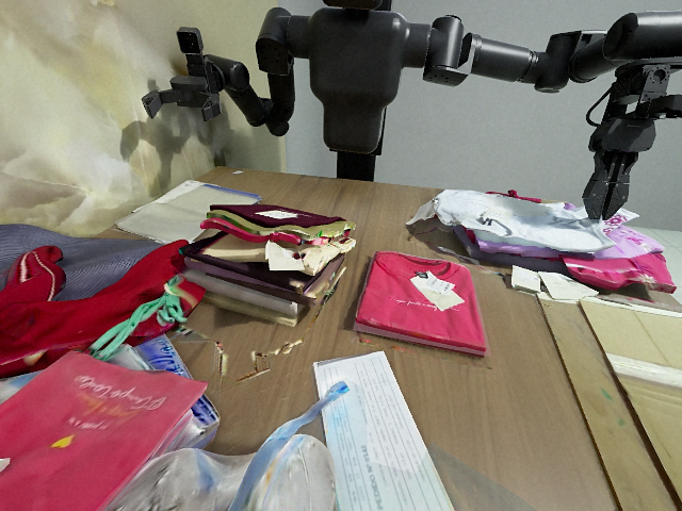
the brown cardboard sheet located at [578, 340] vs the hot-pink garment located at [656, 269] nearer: brown cardboard sheet
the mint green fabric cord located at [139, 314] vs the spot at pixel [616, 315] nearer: mint green fabric cord located at [139, 314]
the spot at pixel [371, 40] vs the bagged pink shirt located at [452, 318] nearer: bagged pink shirt located at [452, 318]
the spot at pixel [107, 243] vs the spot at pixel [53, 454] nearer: spot at pixel [53, 454]
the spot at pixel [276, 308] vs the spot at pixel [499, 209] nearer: spot at pixel [276, 308]
